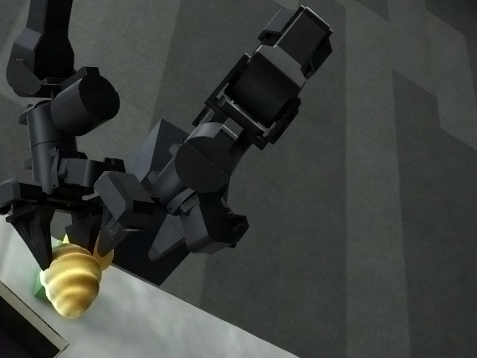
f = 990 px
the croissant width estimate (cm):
6.5
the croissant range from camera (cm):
113.3
